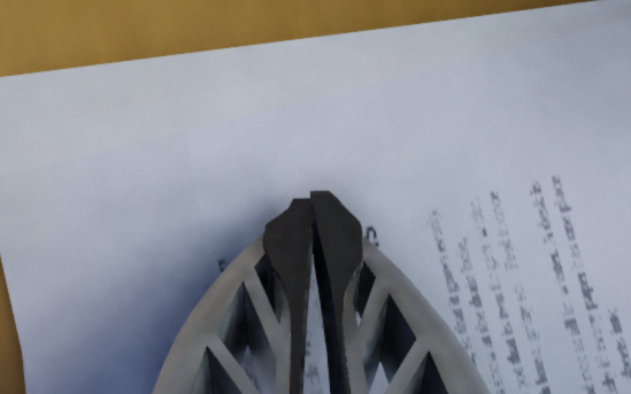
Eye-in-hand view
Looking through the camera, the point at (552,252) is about 16 cm away.
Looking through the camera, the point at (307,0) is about 17 cm away.
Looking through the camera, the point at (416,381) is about 11 cm away.
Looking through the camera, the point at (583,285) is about 16 cm away.
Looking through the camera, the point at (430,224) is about 16 cm away.
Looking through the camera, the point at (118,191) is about 16 cm away.
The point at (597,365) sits 16 cm from the camera.
